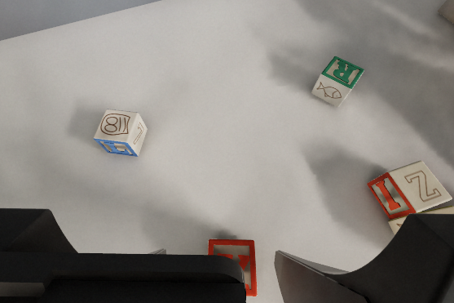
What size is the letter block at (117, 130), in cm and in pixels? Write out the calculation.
True size: about 4.1 cm
Edge pixels: (99, 124), (144, 139)
Apparent size = sqrt((144 - 99)^2 + (139 - 124)^2) = 47 px
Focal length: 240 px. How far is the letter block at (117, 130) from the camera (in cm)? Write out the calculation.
Depth = focal length * true size / apparent size = 240 * 4.1 / 47 = 20.9 cm
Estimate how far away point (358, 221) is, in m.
0.19
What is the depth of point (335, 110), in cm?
23.9
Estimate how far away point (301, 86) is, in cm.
25.5
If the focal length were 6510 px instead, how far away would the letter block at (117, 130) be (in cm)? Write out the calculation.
Depth = focal length * true size / apparent size = 6510 * 4.1 / 47 = 567.9 cm
